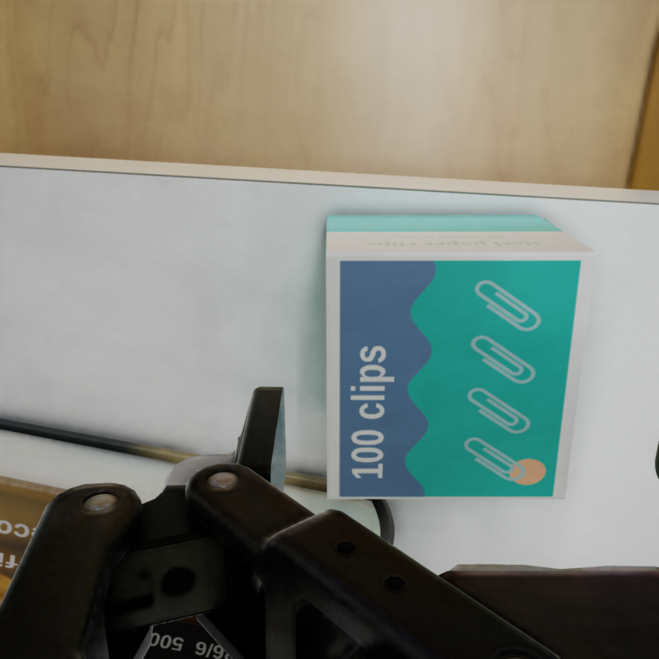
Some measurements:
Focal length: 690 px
Can you measure the point at [185, 260] to the point at [288, 520]?
Options: 0.150 metres | 0.073 metres | 0.311 metres | 0.643 metres
0.150 metres
How far is the point at [305, 260] from me, looking through this camera?
Options: 0.049 metres | 0.108 metres | 0.236 metres
0.236 metres
Give me the depth of the point at [288, 520].
Options: 0.069 metres | 0.101 metres
0.101 metres
Depth to the point at [336, 115], please.
Options: 0.370 metres | 0.619 metres
0.370 metres
What distance separates the point at [348, 130] from the point at [336, 115], in m?
0.010 metres
Identify the one closer to the camera: the point at [369, 210] or the point at [348, 130].
Options: the point at [369, 210] | the point at [348, 130]
the point at [369, 210]
